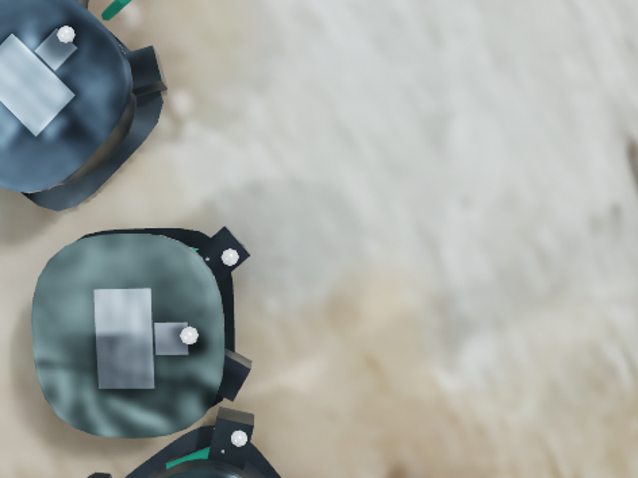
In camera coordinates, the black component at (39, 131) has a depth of 0.110 meters.
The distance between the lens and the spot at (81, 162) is 0.112 meters.
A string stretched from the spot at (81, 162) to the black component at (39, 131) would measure 0.009 meters.
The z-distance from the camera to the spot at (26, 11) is 0.110 meters.
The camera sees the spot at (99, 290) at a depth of 0.111 meters.
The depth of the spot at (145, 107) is 0.131 meters.
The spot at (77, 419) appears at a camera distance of 0.112 meters.
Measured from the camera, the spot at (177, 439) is 0.132 meters away.
